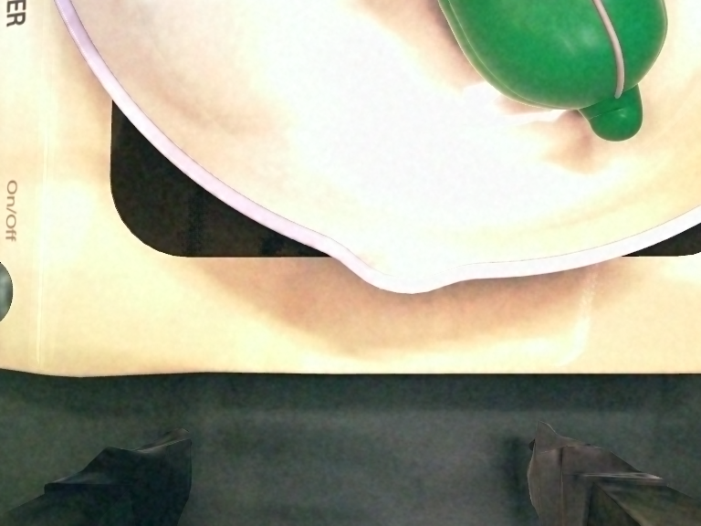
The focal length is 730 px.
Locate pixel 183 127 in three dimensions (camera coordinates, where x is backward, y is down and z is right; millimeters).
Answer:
(-107, -20, -24)

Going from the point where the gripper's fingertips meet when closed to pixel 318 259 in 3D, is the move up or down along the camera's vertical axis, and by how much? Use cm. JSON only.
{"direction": "up", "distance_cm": 3.5}

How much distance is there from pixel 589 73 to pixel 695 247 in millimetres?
44

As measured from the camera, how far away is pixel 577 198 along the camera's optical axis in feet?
0.38

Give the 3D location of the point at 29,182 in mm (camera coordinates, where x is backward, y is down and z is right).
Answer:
(-127, -14, -55)

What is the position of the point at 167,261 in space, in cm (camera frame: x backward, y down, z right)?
(-12.5, 0.0, -3.1)

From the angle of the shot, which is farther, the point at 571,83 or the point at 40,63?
the point at 40,63

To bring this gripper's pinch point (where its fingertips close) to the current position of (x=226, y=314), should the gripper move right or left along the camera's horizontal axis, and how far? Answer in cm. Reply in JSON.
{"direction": "left", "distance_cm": 2.3}

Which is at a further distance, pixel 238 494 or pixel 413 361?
pixel 238 494

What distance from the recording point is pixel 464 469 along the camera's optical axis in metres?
0.16

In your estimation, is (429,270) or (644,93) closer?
(429,270)

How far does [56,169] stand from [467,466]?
100mm

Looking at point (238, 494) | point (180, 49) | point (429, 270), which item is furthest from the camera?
point (238, 494)

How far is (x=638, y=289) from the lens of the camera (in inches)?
4.89

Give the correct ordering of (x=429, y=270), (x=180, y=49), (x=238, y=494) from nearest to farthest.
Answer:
(x=429, y=270)
(x=180, y=49)
(x=238, y=494)

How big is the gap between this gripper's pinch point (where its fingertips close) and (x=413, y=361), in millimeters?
29

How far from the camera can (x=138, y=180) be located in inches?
4.94

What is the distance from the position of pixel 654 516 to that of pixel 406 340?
45 millimetres

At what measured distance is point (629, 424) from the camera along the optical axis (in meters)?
0.16

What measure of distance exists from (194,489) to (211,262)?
58mm

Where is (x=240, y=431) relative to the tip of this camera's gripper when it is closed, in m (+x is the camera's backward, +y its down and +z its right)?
(-0.012, 0.001, -0.025)

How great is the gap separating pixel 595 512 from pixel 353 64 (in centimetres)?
8.1

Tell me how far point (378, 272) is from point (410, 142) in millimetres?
35

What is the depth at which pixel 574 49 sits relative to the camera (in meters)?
0.10

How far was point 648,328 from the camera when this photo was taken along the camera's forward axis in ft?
0.41

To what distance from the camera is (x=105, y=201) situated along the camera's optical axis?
125mm

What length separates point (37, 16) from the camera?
5.01 inches
